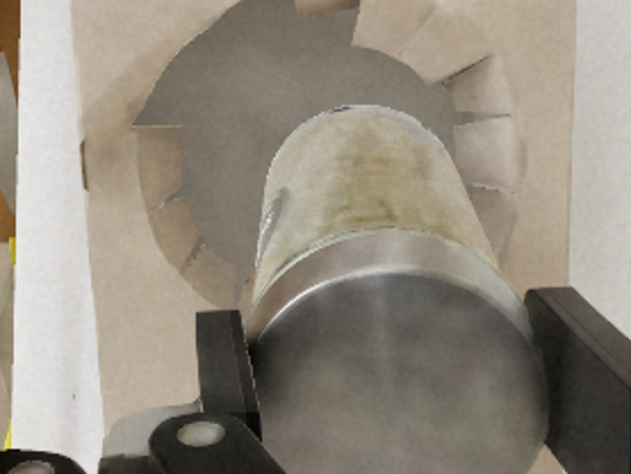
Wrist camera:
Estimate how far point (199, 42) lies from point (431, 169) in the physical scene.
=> approximately 11.7 centimetres
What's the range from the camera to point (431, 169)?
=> approximately 19.6 centimetres
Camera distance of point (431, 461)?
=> approximately 15.8 centimetres
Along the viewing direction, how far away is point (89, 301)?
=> approximately 31.1 centimetres
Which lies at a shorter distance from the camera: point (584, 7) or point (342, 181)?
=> point (342, 181)
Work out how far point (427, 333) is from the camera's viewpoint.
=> approximately 15.0 centimetres
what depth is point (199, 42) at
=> approximately 29.1 centimetres
